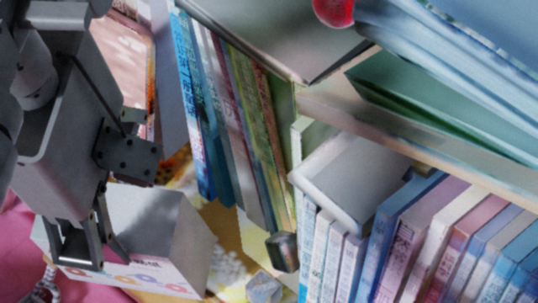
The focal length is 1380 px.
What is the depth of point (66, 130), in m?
0.82
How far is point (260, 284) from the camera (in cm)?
103.0
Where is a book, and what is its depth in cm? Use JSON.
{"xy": [282, 203], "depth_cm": 104.3}
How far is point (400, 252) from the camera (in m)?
0.87
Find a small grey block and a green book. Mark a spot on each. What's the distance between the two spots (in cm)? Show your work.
Small grey block: pixel (260, 284), depth ≈ 103.0 cm
Green book: pixel (392, 82), depth ≈ 86.8 cm
Offset across the image ≈ 16.5 cm
Depth offset = 103.0 - 86.8 = 16.2 cm
Straight-line distance = √(offset across the image² + depth offset²) = √(16.5² + 16.2²) = 23.1 cm
